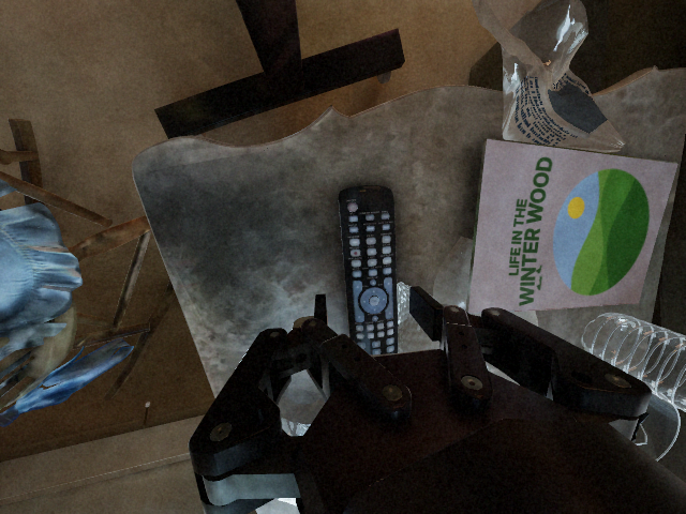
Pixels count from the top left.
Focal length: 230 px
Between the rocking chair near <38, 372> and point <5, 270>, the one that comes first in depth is point <5, 270>.
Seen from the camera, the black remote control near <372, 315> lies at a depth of 8 in.
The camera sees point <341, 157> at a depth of 8 in.
